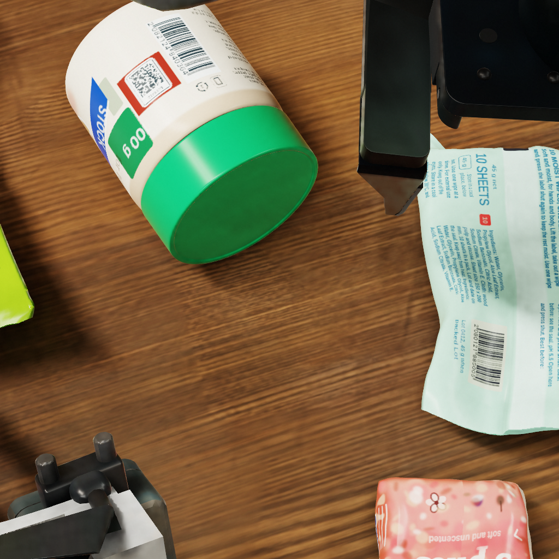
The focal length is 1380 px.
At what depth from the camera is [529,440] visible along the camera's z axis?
0.506 m

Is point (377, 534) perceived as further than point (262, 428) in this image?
No

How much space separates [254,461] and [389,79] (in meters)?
0.157

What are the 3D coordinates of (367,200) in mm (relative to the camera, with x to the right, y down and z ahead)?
(35, -32, 552)

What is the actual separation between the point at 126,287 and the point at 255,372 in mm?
60

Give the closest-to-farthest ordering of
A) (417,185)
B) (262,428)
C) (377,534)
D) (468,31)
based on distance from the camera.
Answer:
(468,31)
(417,185)
(377,534)
(262,428)

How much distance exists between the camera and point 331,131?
568mm

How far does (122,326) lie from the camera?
1.705 feet

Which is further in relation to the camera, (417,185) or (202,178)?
(202,178)

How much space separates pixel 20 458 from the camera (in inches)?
19.39

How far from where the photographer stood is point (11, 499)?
1.591 ft

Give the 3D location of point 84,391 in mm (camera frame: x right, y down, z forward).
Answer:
(-71, 41, 506)

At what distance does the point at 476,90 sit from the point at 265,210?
0.503 ft

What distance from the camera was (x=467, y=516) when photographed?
465 millimetres

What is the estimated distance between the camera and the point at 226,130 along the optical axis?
48.6cm

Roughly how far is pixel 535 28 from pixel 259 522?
201 millimetres

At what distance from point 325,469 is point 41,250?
139mm

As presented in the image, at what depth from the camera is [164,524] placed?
15.70 inches

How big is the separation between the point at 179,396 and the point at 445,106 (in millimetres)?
173

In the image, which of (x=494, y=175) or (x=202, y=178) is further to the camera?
(x=494, y=175)

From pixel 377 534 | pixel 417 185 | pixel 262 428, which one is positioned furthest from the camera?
pixel 262 428

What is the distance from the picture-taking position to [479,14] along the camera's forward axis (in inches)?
15.53

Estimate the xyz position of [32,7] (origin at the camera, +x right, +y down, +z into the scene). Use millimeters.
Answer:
(-105, -116, 590)
